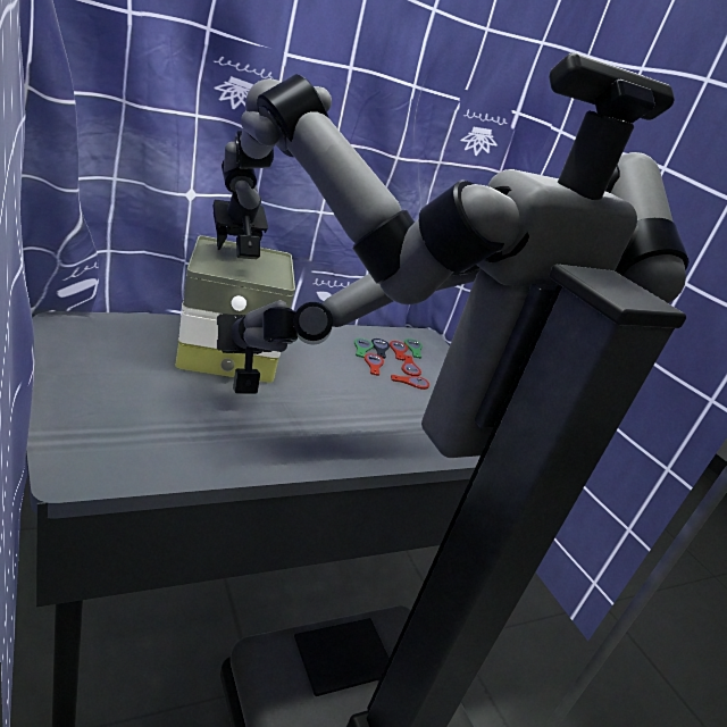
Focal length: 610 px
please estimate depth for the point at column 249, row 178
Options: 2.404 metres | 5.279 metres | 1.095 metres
1.095 metres
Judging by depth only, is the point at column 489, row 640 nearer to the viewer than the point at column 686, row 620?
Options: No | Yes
Yes
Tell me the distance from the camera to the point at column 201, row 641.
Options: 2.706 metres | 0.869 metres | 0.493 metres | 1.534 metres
1.534 metres
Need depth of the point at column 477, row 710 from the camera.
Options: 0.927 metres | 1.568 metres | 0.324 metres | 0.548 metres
1.568 metres
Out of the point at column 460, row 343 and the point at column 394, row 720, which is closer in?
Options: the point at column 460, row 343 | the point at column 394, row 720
the point at column 460, row 343
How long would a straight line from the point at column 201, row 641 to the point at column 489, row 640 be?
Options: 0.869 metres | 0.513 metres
0.869 metres
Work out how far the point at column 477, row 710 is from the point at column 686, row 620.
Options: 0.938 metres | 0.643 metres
0.938 metres
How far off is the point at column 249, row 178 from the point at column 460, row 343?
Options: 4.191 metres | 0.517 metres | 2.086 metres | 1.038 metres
0.517 metres
